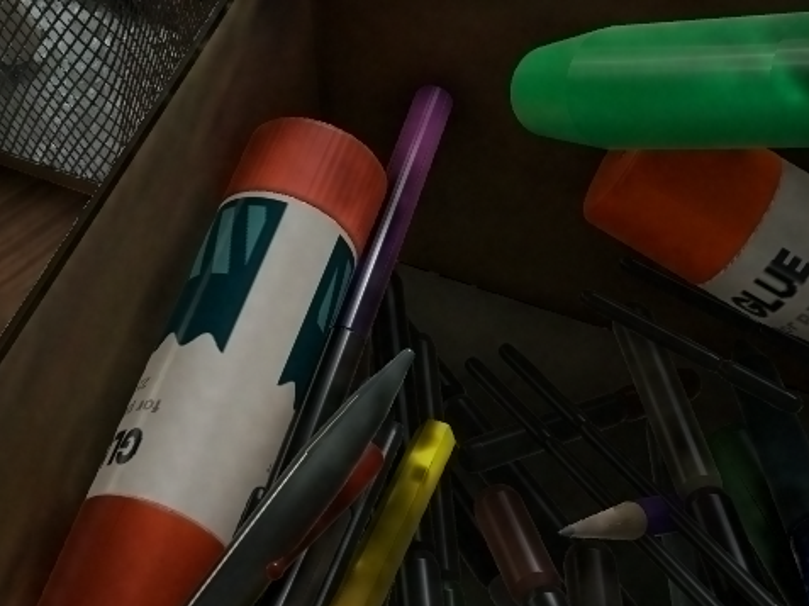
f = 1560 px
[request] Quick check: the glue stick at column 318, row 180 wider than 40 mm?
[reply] No.
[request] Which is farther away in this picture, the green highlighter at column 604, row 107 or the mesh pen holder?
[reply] mesh pen holder
